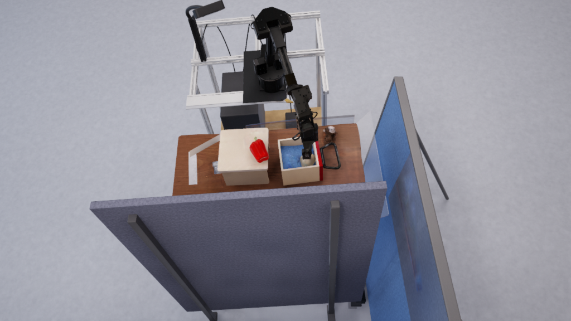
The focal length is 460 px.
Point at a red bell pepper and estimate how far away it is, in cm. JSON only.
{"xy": [259, 154], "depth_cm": 133.7}
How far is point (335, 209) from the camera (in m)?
1.098
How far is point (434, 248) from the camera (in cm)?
120.6
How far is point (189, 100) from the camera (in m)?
1.618
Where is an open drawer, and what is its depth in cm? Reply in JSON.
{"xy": [310, 176], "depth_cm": 140.4}
